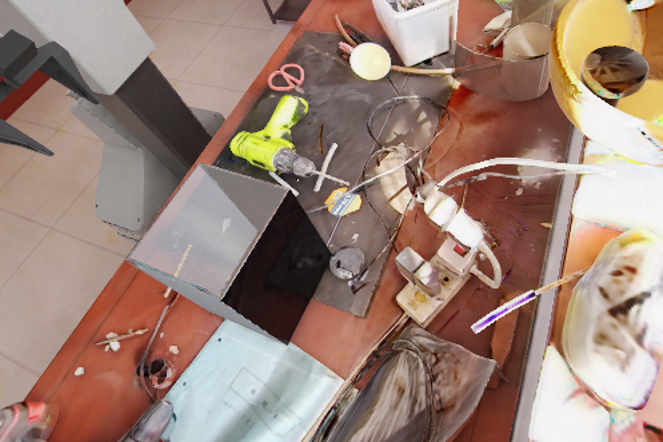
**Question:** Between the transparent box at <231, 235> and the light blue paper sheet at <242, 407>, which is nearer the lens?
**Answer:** The light blue paper sheet is closer to the camera.

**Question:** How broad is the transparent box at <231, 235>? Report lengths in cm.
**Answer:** roughly 24.1 centimeters

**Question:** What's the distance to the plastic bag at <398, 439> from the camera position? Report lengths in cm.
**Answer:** 47.9 centimeters or so.

